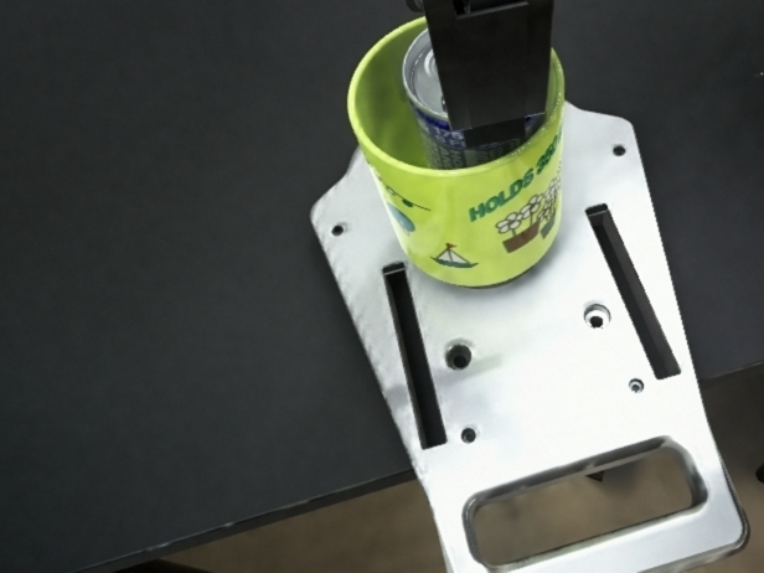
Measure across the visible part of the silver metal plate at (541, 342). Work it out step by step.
Real size ≈ 14.7 cm
Opposite edges: (384, 398), (680, 311)
Size in pixels = √((680 − 384)² + (398 − 311)²) = 309 px
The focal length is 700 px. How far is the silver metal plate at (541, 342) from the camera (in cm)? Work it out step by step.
Distance = focal length × real size ÷ size in pixels = 700 × 14.7 ÷ 309 = 33.3 cm
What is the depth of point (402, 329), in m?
0.369
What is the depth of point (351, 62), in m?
0.476
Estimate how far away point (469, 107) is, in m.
0.178
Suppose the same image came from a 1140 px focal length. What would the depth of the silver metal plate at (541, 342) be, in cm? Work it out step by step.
Distance = focal length × real size ÷ size in pixels = 1140 × 14.7 ÷ 309 = 54.2 cm
